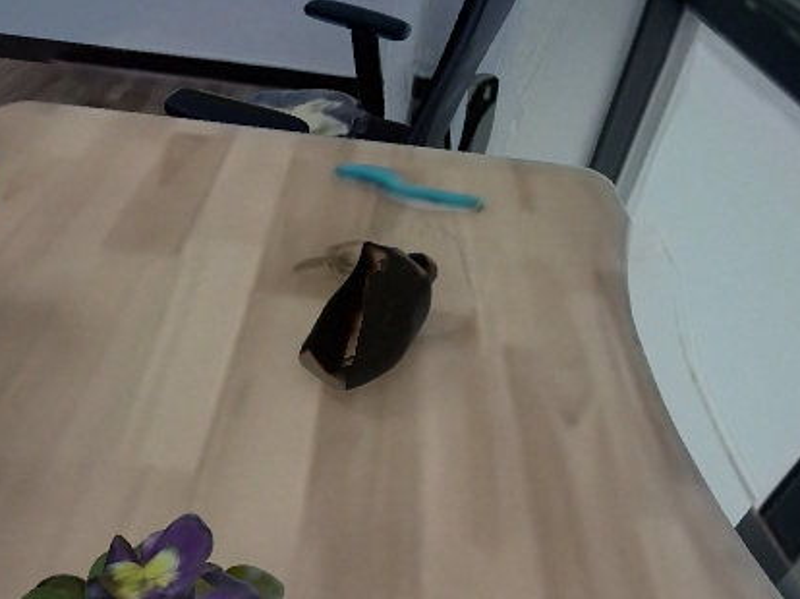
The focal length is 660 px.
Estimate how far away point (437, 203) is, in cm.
75.8
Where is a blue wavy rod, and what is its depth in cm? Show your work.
Location: (381, 178)
Edges: (338, 166), (475, 212)
Size in pixels = √((475 - 338)² + (212 - 166)²) = 145 px
Real size ≈ 17.4 cm
Distance from the camera = focal length · real size / size in pixels = 660 · 17.4 / 145 = 79.2 cm
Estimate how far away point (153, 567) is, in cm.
27.7
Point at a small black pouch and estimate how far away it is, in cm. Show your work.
Location: (391, 315)
Edges: (345, 390), (392, 247)
Size in pixels = √((392 - 345)² + (390 - 247)²) = 151 px
Real size ≈ 11.8 cm
Distance from the camera = focal length · real size / size in pixels = 660 · 11.8 / 151 = 51.6 cm
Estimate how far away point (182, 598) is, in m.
0.264
